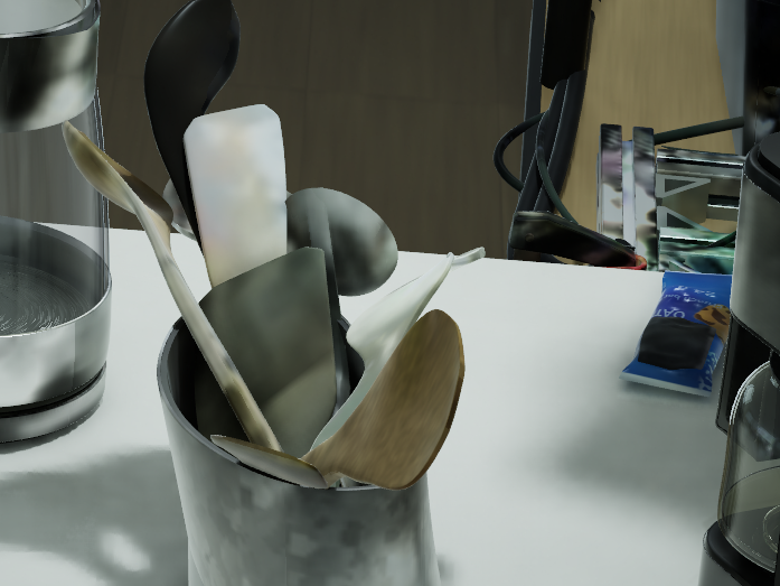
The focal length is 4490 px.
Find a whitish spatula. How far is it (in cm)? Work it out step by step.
Position in the image: (251, 158)
Opposite edges: (193, 203), (286, 186)
Apparent size = √((286 − 193)² + (203 − 186)²) = 95 px
Actual size ≈ 4.7 cm
Distance from the camera = focal length × actual size / apparent size = 4490 × 4.7 / 95 = 222.1 cm
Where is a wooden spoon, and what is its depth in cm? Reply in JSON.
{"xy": [382, 453], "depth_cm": 199.2}
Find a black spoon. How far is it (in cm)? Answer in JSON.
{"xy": [182, 58], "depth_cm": 226.1}
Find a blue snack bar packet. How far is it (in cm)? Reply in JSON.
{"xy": [699, 316], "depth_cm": 252.4}
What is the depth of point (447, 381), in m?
1.958
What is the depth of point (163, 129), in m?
2.251
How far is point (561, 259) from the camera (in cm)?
305.6
